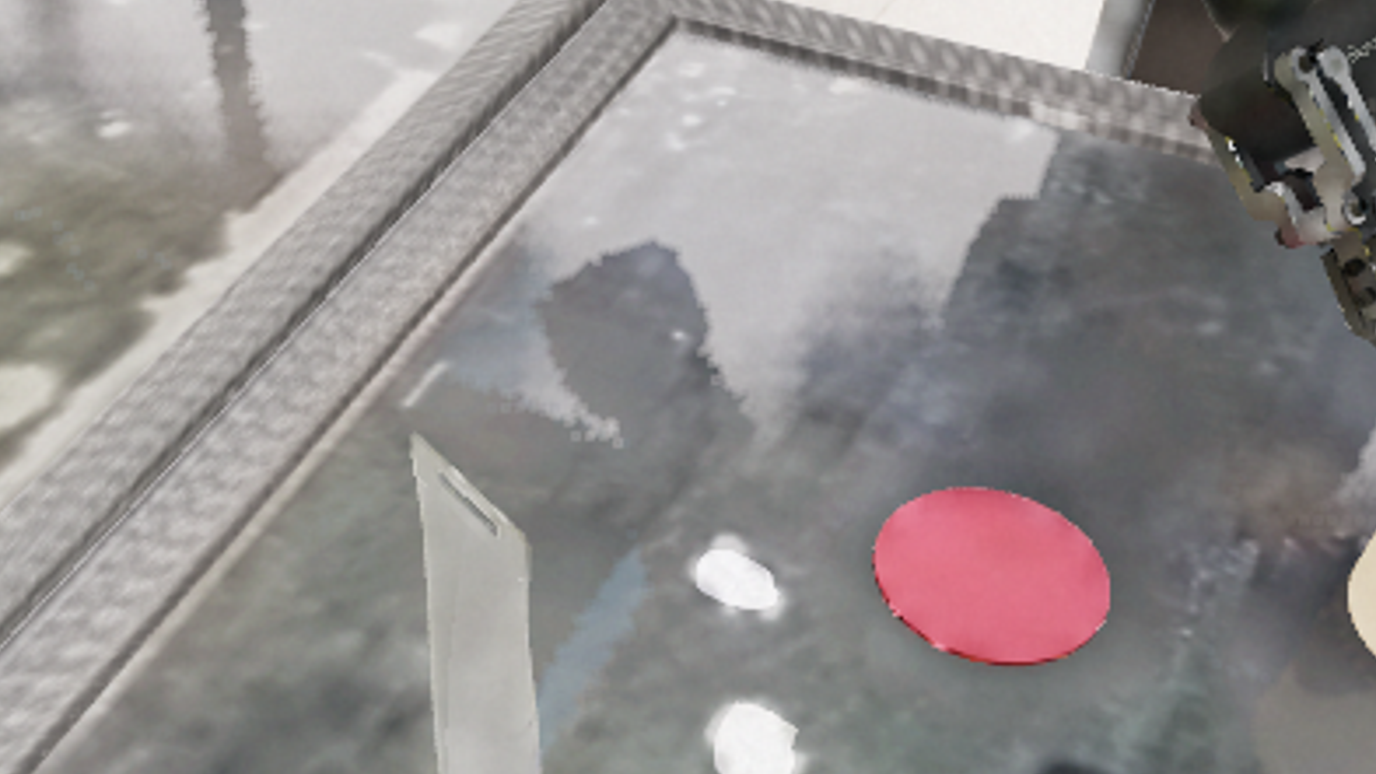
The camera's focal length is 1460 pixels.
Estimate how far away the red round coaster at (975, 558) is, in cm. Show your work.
Real size ≈ 8.9 cm
Edge pixels: (879, 539), (1106, 615)
Size in pixels = √((1106 - 879)² + (615 - 539)²) = 239 px
Distance from the camera = focal length · real size / size in pixels = 1460 · 8.9 / 239 = 54.4 cm
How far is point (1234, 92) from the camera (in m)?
0.43
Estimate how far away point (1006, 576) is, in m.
0.57
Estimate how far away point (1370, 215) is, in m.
0.43
